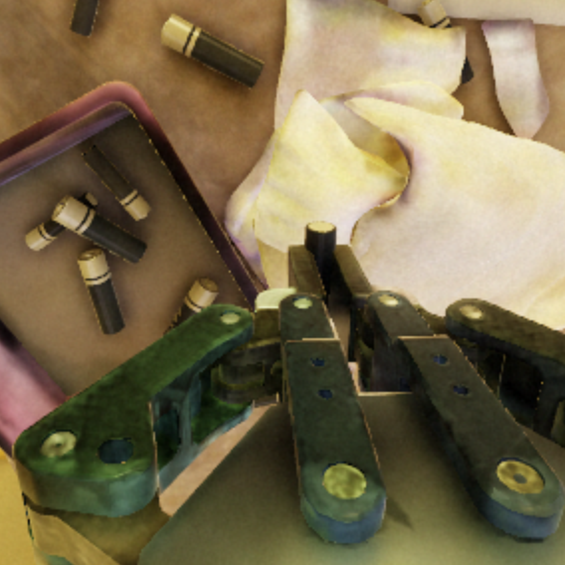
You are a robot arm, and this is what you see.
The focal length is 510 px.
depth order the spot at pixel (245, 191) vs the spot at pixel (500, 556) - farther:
the spot at pixel (245, 191)
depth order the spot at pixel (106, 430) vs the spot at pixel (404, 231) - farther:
the spot at pixel (404, 231)
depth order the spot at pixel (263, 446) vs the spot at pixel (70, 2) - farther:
the spot at pixel (70, 2)
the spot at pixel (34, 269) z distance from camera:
28.3cm
